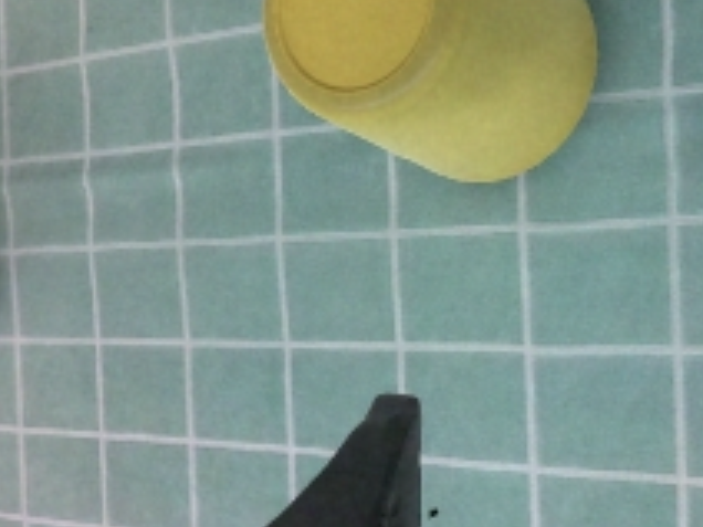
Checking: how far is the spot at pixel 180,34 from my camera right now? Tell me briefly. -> Roughly 339mm from the viewpoint.
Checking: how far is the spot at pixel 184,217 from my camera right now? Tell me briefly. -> Roughly 343mm from the viewpoint.
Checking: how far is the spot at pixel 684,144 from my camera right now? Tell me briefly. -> Roughly 244mm from the viewpoint.
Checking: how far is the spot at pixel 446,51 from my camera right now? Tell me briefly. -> Roughly 195mm from the viewpoint.
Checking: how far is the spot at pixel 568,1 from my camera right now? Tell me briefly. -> Roughly 243mm from the viewpoint.
